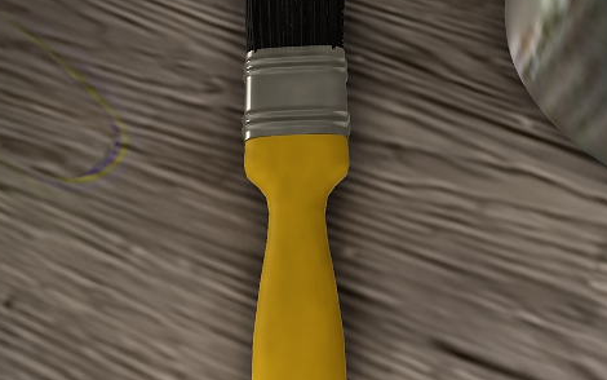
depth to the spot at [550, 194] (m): 0.174
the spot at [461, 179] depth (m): 0.175
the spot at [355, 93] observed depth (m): 0.186
